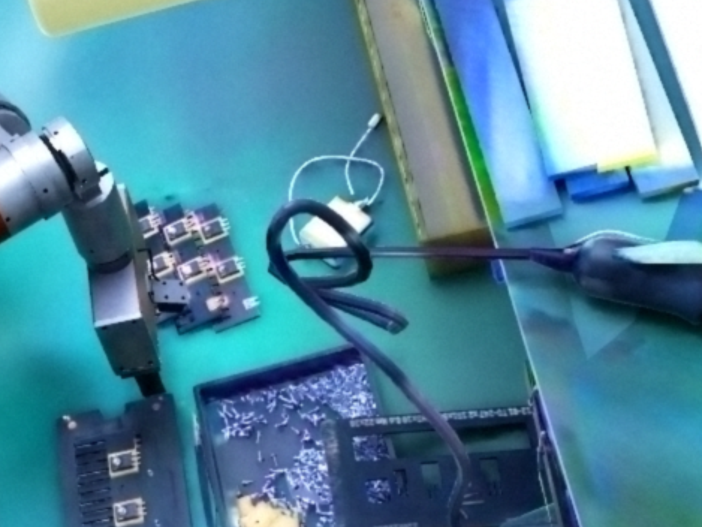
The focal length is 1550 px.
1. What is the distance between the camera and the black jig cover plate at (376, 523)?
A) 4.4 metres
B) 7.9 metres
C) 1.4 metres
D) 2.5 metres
C
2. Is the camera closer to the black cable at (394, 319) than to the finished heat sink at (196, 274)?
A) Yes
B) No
A
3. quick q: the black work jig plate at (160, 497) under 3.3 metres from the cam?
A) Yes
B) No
A
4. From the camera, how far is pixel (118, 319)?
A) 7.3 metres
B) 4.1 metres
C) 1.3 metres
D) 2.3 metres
C
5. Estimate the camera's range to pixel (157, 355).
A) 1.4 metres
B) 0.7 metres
A
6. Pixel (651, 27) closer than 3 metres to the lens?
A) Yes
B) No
A
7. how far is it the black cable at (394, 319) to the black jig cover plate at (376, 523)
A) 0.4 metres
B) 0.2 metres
A
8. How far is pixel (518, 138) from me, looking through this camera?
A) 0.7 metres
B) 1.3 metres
B
